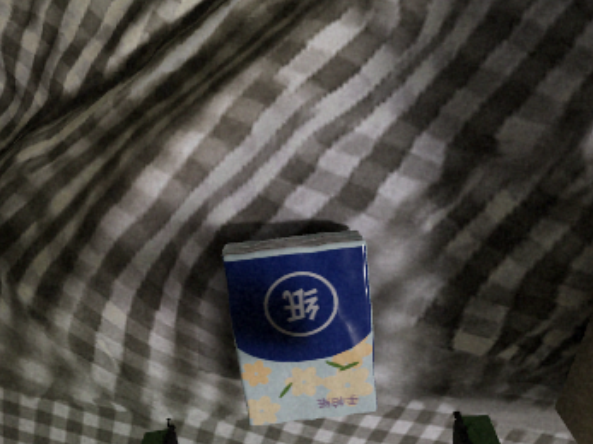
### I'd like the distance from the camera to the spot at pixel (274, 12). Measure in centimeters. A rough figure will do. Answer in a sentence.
The estimated depth of the spot at pixel (274, 12) from the camera is 26 centimeters.

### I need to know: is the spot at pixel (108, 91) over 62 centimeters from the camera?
no

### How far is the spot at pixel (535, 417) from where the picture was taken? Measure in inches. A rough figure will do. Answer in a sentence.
From the viewpoint of this photo, the spot at pixel (535, 417) is 11 inches away.

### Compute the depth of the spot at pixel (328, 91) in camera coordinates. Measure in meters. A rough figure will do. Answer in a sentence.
Along the camera's viewing axis, the spot at pixel (328, 91) is 0.23 meters out.

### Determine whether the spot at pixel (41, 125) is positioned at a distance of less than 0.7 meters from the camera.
yes

